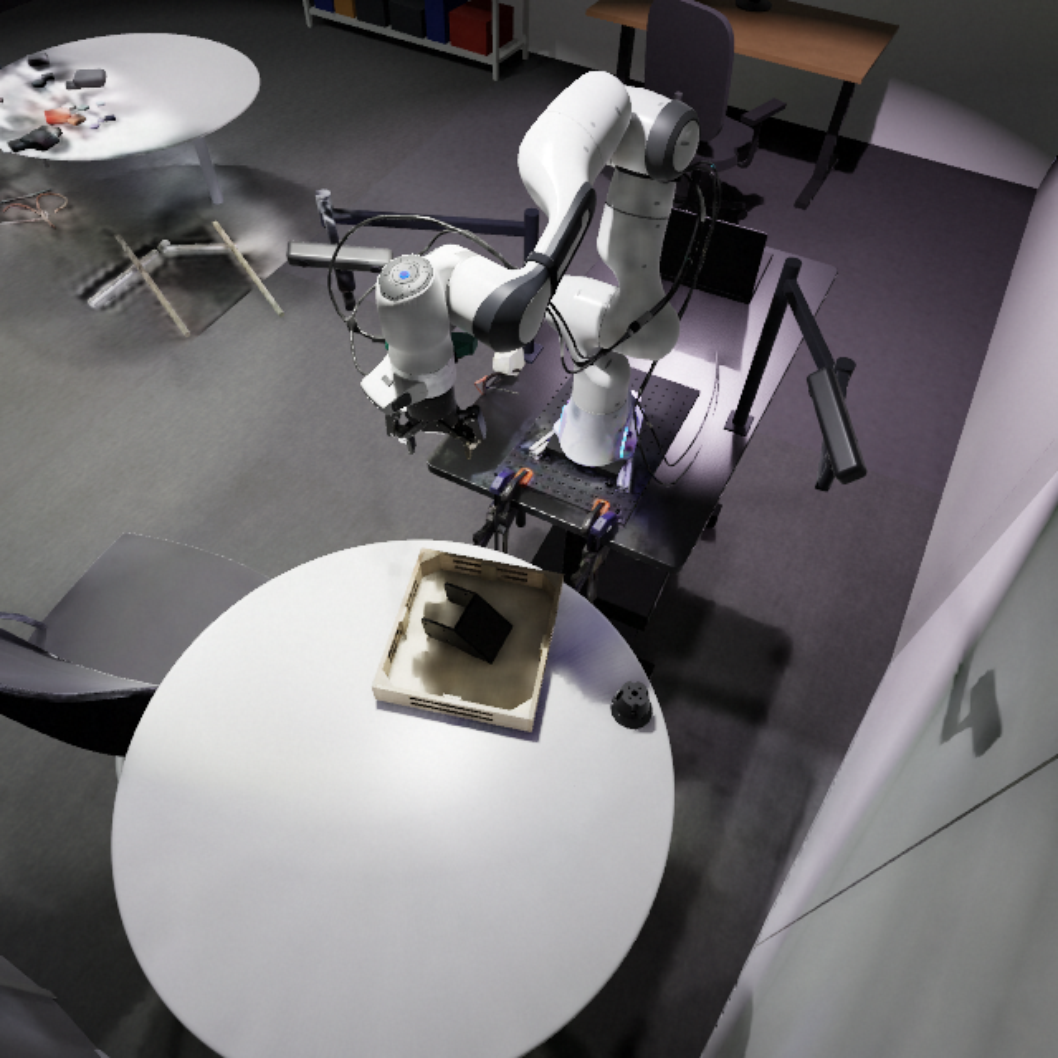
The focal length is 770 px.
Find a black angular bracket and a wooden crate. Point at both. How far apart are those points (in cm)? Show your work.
Black angular bracket: at (475, 635), depth ≈ 138.3 cm
Wooden crate: at (397, 676), depth ≈ 137.4 cm
Difference across the image ≈ 15.6 cm
Depth difference = 138.3 − 137.4 = 0.9 cm
Straight-line distance = √(difference across the image² + depth difference²) = √(15.6² + 0.9²) = 15.6 cm
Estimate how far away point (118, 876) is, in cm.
116.5
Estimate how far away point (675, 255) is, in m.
2.012
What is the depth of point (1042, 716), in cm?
105.3
